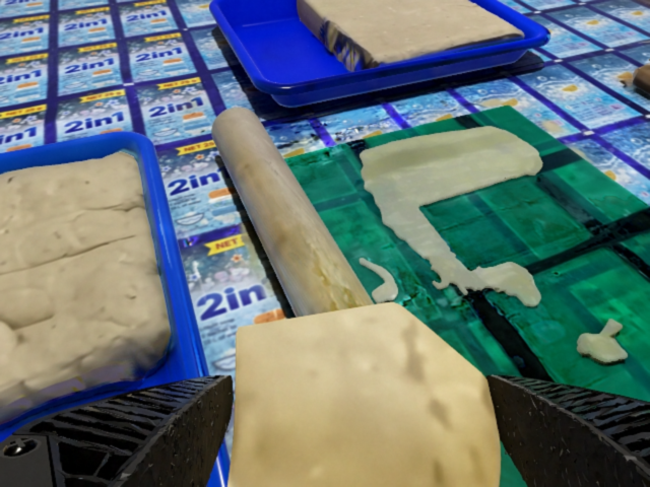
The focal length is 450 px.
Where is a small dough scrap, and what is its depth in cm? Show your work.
Pixel: (603, 344)
Endpoints: (577, 347), (616, 339)
Size in the image = √((616 - 577)² + (347 - 339)²) = 40 px
Actual size ≈ 2.4 cm
Distance from the camera = focal length × actual size / size in the image = 450 × 2.4 / 40 = 27.0 cm
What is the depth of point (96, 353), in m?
0.235
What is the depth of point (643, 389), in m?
0.252
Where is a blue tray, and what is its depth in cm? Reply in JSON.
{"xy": [278, 32], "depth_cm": 57.1}
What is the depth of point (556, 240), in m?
0.330
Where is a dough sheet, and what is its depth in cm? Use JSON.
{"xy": [386, 171], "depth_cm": 37.7}
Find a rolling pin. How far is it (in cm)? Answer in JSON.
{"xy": [321, 278], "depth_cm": 25.1}
